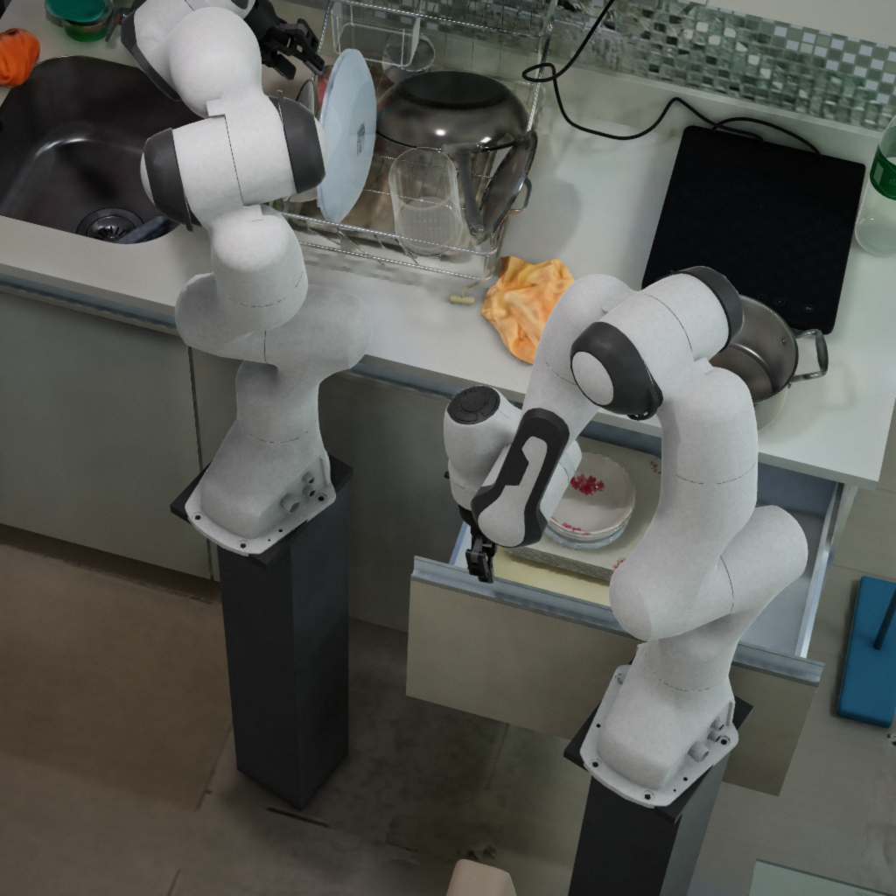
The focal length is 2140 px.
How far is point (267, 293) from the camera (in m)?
2.559
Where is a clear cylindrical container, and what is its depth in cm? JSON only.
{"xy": [427, 220], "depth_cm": 308.6}
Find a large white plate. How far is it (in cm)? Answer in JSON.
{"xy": [346, 145], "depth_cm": 313.3}
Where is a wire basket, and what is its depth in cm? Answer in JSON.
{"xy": [398, 42], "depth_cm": 326.1}
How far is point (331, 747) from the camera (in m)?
3.689
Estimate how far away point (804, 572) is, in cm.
348.1
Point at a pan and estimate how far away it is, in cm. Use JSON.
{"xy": [449, 109], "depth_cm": 324.4}
